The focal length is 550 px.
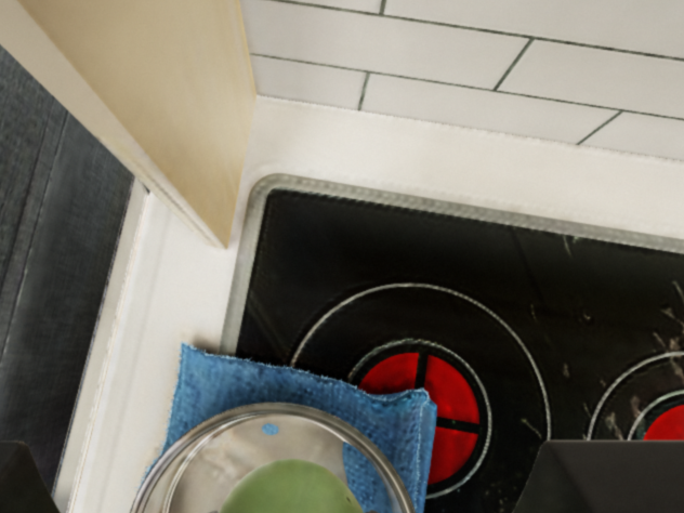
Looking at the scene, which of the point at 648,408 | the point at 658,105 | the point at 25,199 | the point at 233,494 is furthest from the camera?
the point at 25,199

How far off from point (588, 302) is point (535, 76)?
9.7 centimetres

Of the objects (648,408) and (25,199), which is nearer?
(648,408)

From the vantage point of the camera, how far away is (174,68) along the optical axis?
0.13 metres

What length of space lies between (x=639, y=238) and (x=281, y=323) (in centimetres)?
15.5

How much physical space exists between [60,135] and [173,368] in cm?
17.4

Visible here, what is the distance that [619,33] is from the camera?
174 mm

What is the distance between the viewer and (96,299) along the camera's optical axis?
1.346 ft

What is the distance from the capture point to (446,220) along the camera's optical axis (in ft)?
0.79

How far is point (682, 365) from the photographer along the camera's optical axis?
0.781 feet

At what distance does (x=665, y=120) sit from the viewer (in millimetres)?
224

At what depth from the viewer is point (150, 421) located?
0.734ft

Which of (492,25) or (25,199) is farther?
(25,199)

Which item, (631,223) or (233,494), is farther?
(631,223)

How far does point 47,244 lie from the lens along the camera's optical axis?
0.32 m

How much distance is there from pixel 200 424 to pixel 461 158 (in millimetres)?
157

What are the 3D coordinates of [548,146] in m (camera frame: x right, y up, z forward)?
(0.091, 0.050, 0.255)

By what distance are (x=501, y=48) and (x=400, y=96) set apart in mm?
53

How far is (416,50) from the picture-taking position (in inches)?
7.77

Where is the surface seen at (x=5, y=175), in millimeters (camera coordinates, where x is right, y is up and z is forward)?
(-170, 41, 266)

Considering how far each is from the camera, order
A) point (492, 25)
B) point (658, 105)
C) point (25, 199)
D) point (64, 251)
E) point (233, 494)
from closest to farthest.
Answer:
point (233, 494) → point (492, 25) → point (658, 105) → point (25, 199) → point (64, 251)

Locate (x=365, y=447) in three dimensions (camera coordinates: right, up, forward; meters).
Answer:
(0.007, -0.064, 0.190)

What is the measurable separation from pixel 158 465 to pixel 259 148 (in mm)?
137
